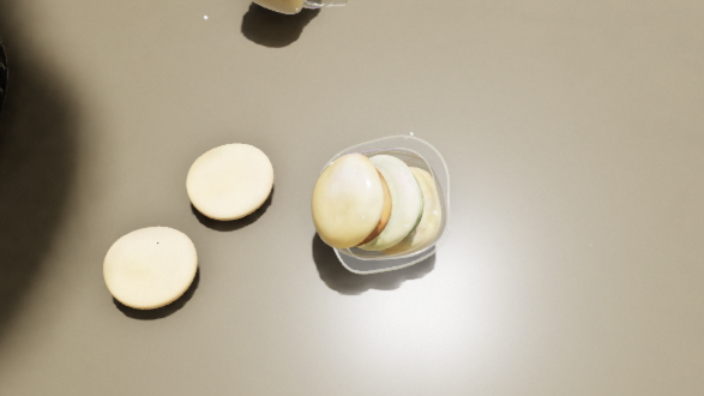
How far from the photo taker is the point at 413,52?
184 millimetres

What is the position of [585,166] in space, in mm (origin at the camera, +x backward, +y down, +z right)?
(-160, -10, 71)

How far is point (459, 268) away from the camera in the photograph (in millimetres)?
146

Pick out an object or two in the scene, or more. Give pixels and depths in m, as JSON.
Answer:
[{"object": "cream disc", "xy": [127, 267], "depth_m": 0.142}]

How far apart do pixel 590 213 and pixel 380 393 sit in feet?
0.258

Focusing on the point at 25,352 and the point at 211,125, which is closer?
the point at 25,352

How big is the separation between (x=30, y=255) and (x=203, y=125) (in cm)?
6.0

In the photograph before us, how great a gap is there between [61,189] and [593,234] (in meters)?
0.156

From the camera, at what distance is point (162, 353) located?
0.139m

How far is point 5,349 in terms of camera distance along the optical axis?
141 millimetres

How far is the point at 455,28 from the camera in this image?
0.619 ft

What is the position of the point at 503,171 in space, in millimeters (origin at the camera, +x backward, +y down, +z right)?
(-160, -8, 46)

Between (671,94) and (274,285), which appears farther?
(671,94)

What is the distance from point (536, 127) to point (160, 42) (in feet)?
0.432

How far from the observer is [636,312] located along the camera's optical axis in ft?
0.454

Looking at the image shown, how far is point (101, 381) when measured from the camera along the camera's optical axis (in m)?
0.137

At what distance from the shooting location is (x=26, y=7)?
20.1 centimetres
